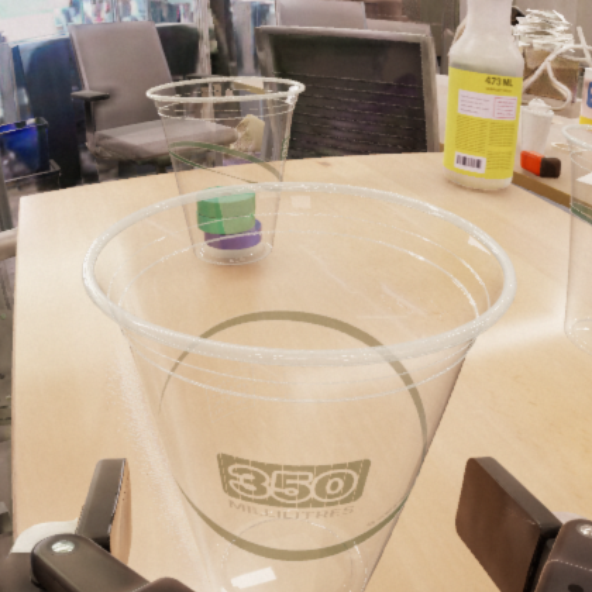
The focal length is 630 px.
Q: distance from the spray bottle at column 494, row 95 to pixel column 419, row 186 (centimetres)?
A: Around 10.8 cm.
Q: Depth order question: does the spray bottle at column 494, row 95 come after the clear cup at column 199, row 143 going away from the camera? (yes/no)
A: Yes.
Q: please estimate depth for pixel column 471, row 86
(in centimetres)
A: Around 52.6 cm.
